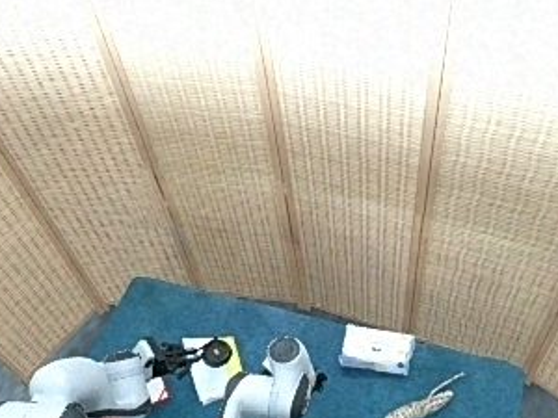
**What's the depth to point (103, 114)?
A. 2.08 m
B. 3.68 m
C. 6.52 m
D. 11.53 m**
A

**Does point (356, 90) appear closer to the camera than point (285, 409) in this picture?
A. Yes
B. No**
B

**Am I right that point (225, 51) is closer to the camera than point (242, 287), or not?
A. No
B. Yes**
B

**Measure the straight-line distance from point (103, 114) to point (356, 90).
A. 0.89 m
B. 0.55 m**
A

